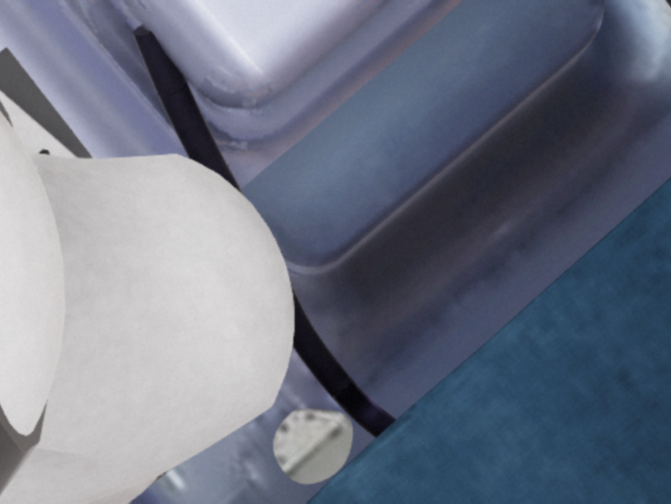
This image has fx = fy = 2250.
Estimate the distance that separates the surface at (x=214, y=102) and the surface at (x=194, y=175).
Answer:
Roughly 364mm.
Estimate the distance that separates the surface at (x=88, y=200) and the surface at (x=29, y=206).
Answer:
Roughly 282mm.
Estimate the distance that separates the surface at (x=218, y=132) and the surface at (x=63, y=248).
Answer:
Roughly 558mm.
